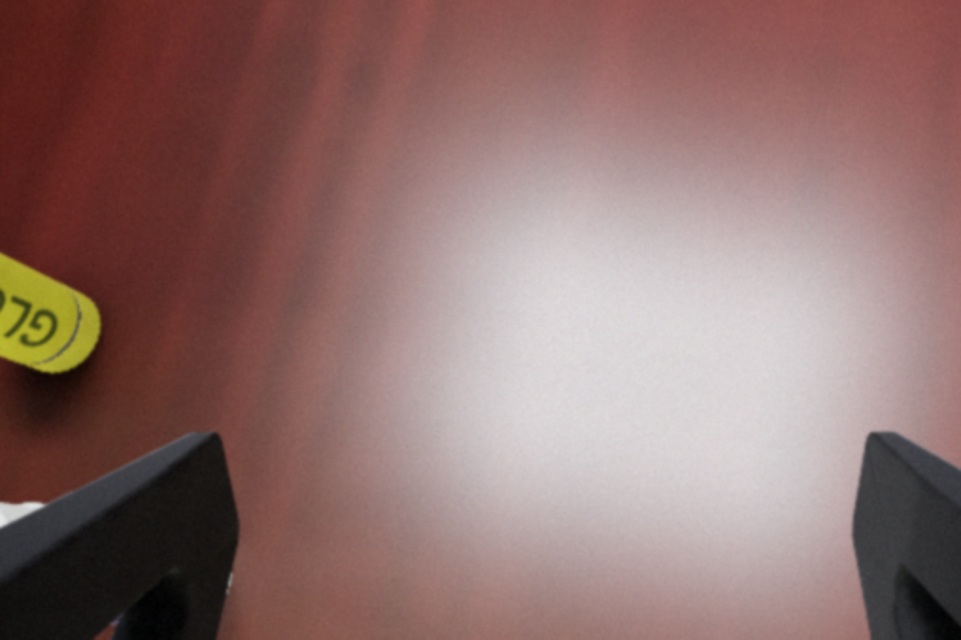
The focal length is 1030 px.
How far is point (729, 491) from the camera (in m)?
0.26
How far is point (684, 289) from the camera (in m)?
0.28
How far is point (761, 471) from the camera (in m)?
0.26
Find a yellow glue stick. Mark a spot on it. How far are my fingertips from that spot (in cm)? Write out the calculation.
Where the fingertips would meet: at (544, 478), depth ≈ 11.1 cm
Yellow glue stick: at (27, 320), depth ≈ 27.1 cm
Ahead = object depth - fingertip depth = 27.1 - 11.1 = 16.0 cm
Right of the fingertips ≈ -14.2 cm
Down from the fingertips ≈ -1.4 cm
Straight-line distance = sqrt(ahead^2 + right^2 + down^2) = sqrt(16.0^2 + (-14.2)^2 + (-1.4)^2) = 21.4 cm
